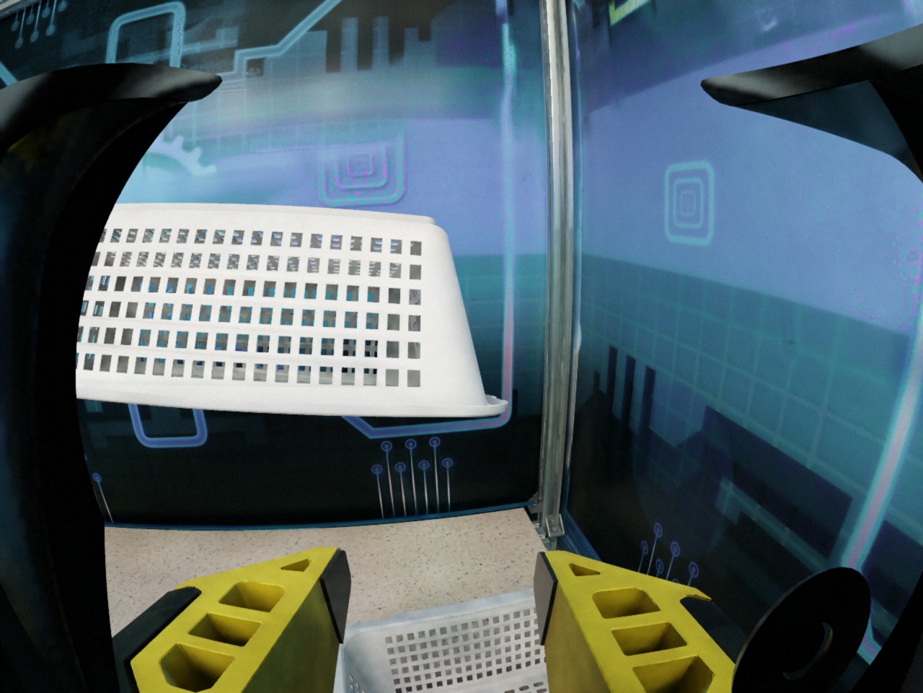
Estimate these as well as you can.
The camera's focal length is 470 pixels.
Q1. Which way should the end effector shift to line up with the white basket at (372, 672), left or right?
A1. The white basket at (372, 672)? left.

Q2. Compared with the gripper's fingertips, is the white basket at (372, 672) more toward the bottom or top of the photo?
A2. The white basket at (372, 672) is nearer the bottom of the photo than the gripper's fingertips.

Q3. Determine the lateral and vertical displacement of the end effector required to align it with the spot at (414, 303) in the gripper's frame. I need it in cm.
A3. It's 3.5 cm left and 2.9 cm down.

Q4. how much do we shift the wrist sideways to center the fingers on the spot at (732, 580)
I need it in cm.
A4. About 24.7 cm right.

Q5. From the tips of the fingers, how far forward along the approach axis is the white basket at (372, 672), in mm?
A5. Approximately 148 mm.

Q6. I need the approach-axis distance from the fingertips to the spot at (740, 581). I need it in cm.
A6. 14.8 cm forward.

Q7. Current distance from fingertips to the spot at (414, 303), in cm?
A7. Around 31.1 cm to the spot at (414, 303).

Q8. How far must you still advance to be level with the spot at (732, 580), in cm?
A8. 15.7 cm ahead.

